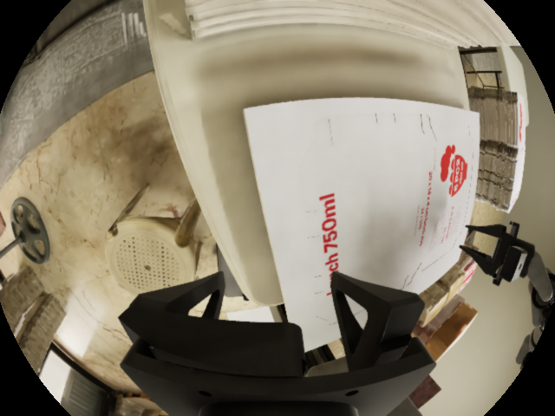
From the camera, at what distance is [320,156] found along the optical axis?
174 millimetres

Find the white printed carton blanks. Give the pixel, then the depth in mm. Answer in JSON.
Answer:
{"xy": [386, 212], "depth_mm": 221}

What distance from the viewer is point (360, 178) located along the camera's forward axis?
0.634 ft

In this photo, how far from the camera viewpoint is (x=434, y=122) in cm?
19.9

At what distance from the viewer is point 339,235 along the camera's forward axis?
0.210 m

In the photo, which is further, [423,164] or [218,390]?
[423,164]

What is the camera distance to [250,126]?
149 mm

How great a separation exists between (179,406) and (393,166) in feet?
0.857

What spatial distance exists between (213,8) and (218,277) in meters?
0.202

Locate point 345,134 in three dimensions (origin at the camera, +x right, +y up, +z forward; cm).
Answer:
(6.4, 6.8, 17.3)

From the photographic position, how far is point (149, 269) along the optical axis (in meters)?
0.494

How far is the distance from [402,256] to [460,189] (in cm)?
19.0

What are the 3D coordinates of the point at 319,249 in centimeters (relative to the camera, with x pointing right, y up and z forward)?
(4.5, -4.4, 20.9)

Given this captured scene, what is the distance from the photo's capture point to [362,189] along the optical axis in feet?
0.652

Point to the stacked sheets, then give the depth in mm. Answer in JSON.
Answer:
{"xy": [420, 36], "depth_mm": 180}

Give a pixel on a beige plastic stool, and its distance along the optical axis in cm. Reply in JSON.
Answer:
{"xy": [135, 243], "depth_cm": 45.7}

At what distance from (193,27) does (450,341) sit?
5.865 feet

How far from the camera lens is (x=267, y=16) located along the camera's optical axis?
130 mm

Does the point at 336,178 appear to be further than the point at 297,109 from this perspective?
Yes

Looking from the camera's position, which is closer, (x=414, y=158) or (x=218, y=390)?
(x=218, y=390)
